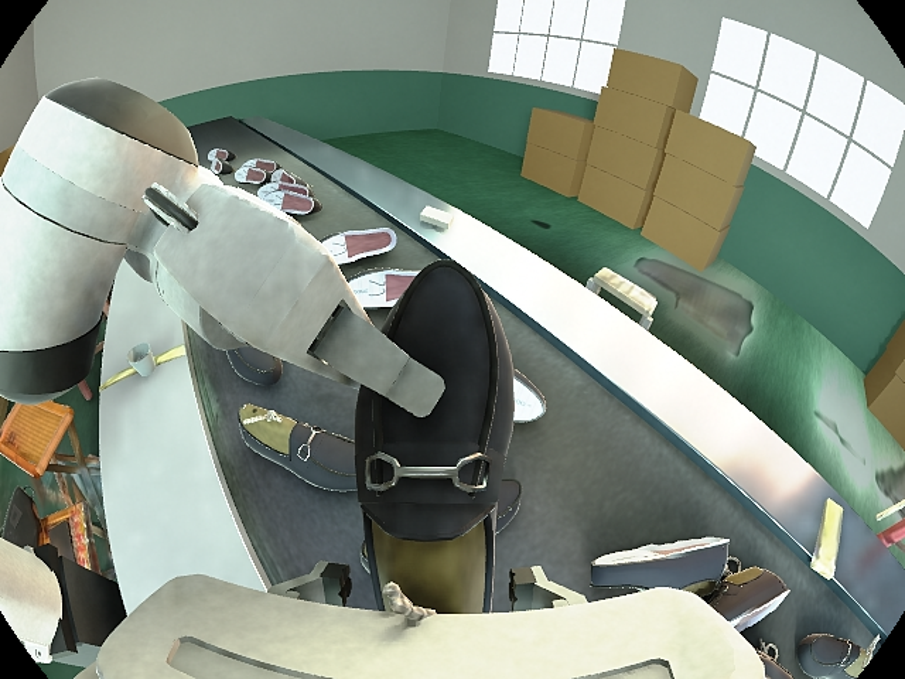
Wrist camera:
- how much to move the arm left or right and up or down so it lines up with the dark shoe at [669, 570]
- To line the gripper up with the dark shoe at [669, 570], it should move 0.284 metres right and 0.159 metres down.
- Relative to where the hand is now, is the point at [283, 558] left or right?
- Measured against the claw, the point at [283, 558] lies left.
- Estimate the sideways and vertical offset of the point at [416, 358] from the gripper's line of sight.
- Depth aside, aligning with the point at [416, 358] needs a move of 0.006 metres left and 0.108 metres up.
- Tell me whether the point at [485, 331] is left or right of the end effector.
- To reach the point at [485, 331], the hand has to go right.
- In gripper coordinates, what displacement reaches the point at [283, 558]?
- The fingertips will meet the point at [283, 558] after a gripper-frame move of 0.211 metres left, 0.152 metres down and 0.248 metres forward.
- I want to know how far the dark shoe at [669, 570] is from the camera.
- The range from the camera to the dark shoe at [669, 570] is 0.335 metres.
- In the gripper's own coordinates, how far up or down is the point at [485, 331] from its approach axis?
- The gripper's vertical error to the point at [485, 331], expressed in its own frame, is 0.122 metres up.
